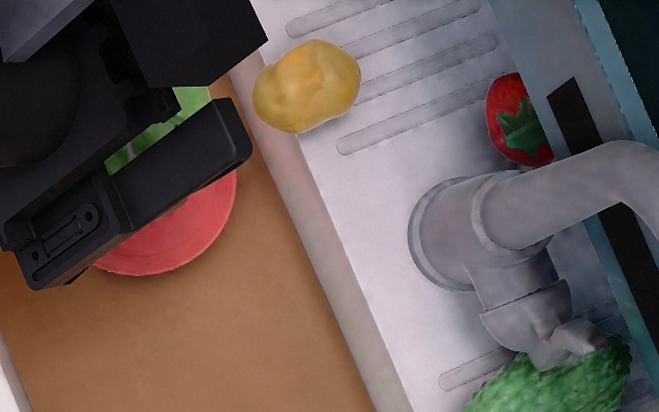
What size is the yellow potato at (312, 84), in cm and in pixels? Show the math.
Actual size: about 4.5 cm
Endpoints: (261, 119), (353, 57)
Size in pixels = sqrt((353 - 261)^2 + (119 - 57)^2) = 111 px
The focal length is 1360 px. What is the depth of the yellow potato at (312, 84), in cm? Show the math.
Distance = focal length * actual size / size in pixels = 1360 * 4.5 / 111 = 55.1 cm
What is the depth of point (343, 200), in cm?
57.3
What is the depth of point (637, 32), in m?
0.498
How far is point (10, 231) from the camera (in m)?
0.452
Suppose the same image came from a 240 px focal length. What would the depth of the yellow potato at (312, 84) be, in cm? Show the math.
Distance = focal length * actual size / size in pixels = 240 * 4.5 / 111 = 9.7 cm
